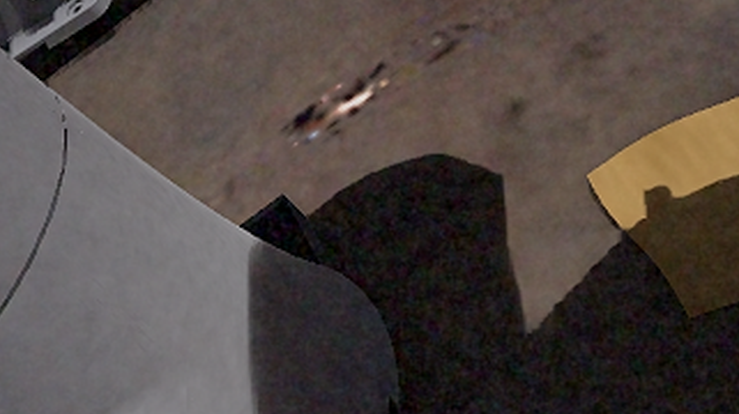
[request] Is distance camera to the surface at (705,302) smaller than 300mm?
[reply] yes
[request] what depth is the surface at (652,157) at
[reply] Around 259mm.
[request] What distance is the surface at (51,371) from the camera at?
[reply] I'd estimate 140mm.
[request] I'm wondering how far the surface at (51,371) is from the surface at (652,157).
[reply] My estimate is 221mm.
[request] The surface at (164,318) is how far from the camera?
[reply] Roughly 162mm from the viewpoint.
